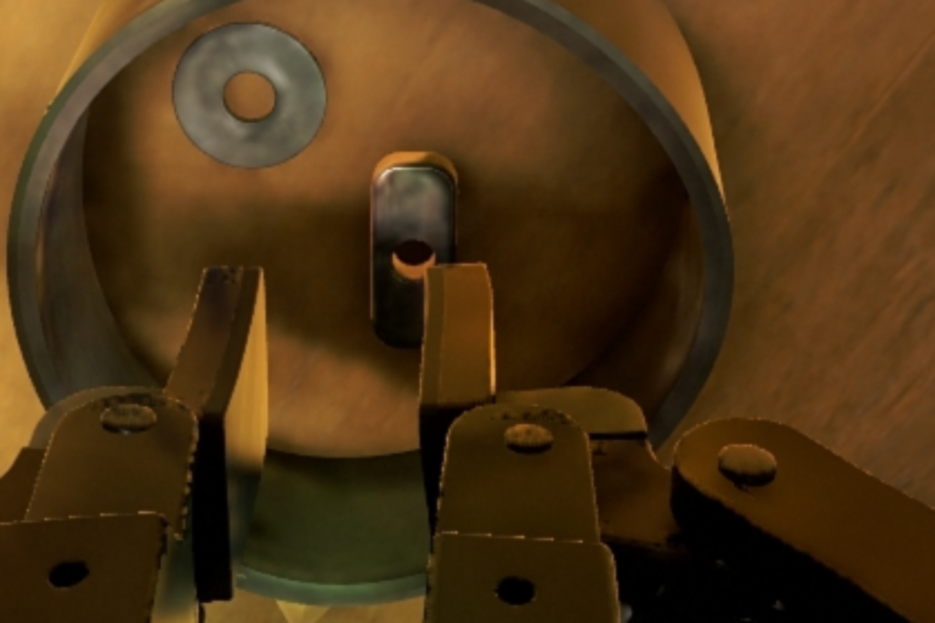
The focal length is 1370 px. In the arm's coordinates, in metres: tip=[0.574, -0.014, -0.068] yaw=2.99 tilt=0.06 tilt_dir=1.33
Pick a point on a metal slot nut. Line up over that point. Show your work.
Metal slot nut: at (411, 181)
Where the gripper would land: (359, 252)
Offset right in the image ≈ 0.007 m
Offset up in the image ≈ 0.012 m
Image right, in the arm's axes = (cos(yaw), sin(yaw)) = (cos(2.99), sin(2.99)) = (-0.989, 0.151)
Image up, in the arm's axes = (-sin(yaw), cos(yaw)) = (-0.151, -0.989)
Move = offset right · image right + offset up · image up = 0.007 · (-0.989, 0.151) + 0.012 · (-0.151, -0.989) = (-0.009, -0.011) m
New position = tip + move = (0.574, -0.014) + (-0.009, -0.011) = (0.565, -0.025) m
Distance to move = √((-0.009)² + (-0.011)²) = 0.014 m
Lined up to begin with (within 0.02 m)? 0.014 < 0.02, so yes
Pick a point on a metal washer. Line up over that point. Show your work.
Metal washer: at (246, 39)
Where the gripper would land: (359, 252)
Offset right in the image ≈ -0.013 m
Offset up in the image ≈ 0.029 m
Image right, in the arm's axes = (cos(yaw), sin(yaw)) = (cos(2.99), sin(2.99)) = (-0.989, 0.151)
Image up, in the arm's axes = (-sin(yaw), cos(yaw)) = (-0.151, -0.989)
Move = offset right · image right + offset up · image up = -0.013 · (-0.989, 0.151) + 0.029 · (-0.151, -0.989) = (0.008, -0.031) m
New position = tip + move = (0.574, -0.014) + (0.008, -0.031) = (0.582, -0.045) m
Distance to move = √(0.008² + (-0.031)²) = 0.032 m
Lined up to begin with (within 0.02 m)? 0.032 ≥ 0.02, so no
